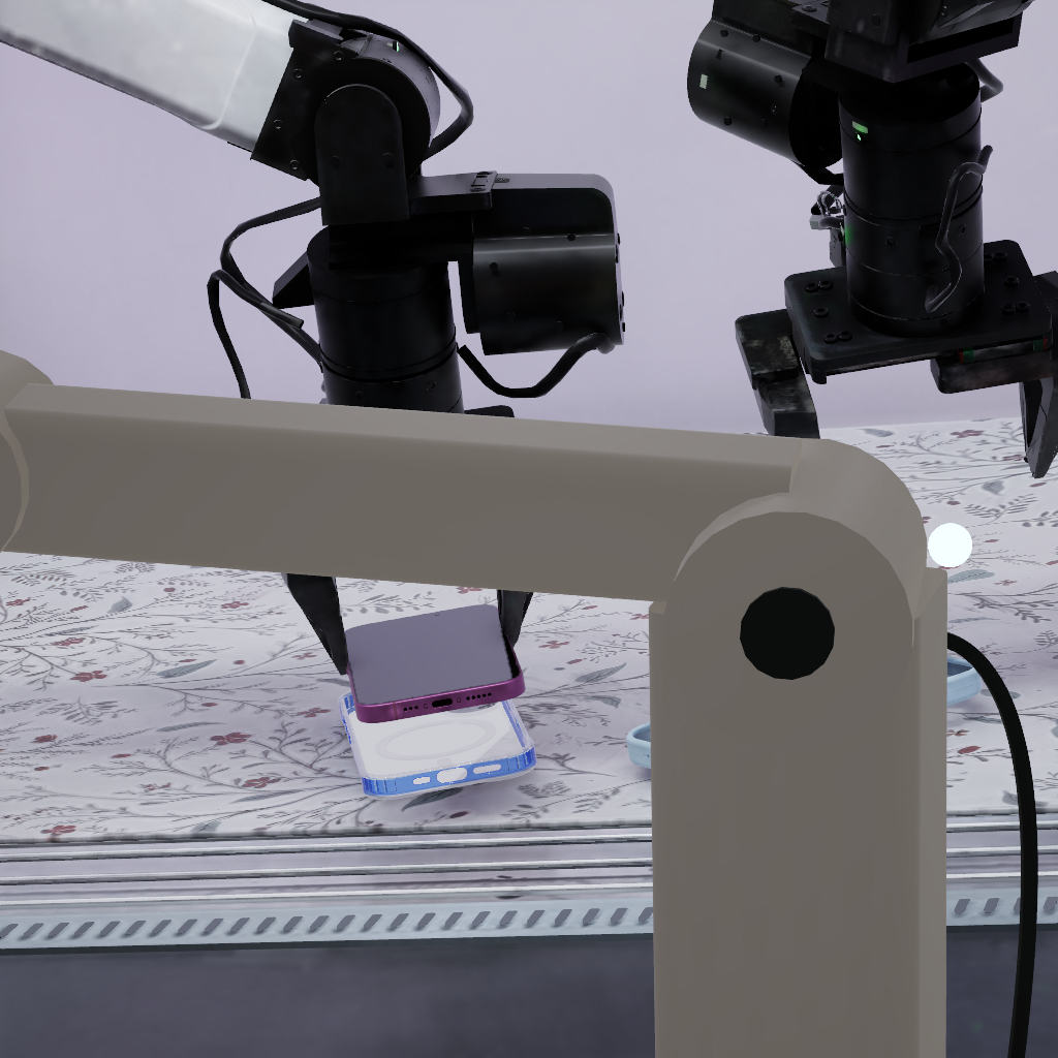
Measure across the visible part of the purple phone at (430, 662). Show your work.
Physical size ≈ 7.1 cm
Endpoints: (349, 677), (513, 648)
Apparent size = √((513 − 349)² + (677 − 648)²) = 167 px
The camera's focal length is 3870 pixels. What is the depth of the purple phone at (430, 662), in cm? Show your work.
Distance from the camera = focal length × physical size / apparent size = 3870 × 7.1 / 167 = 164.5 cm
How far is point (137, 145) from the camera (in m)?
2.377
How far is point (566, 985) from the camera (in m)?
1.422
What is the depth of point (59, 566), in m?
2.169
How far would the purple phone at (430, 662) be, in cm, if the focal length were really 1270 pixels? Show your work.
Distance from the camera = focal length × physical size / apparent size = 1270 × 7.1 / 167 = 54.0 cm
